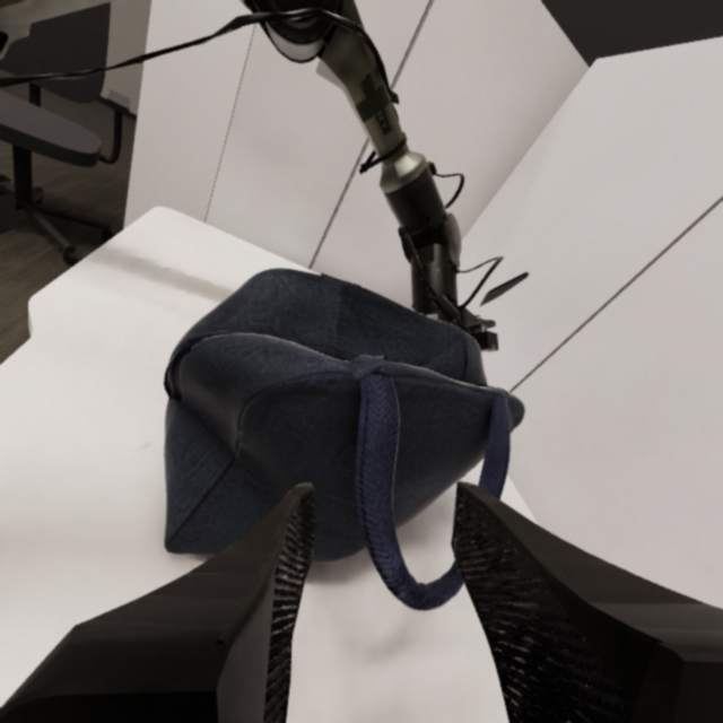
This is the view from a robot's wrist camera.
The distance between the camera and pixel (682,163) comes out to 40.0 centimeters.
In this image, the depth of the dark blue lunch bag near (360,395) is roughly 13.9 centimeters.
Pixel (386,476) appears at a camera distance of 13.2 centimeters.
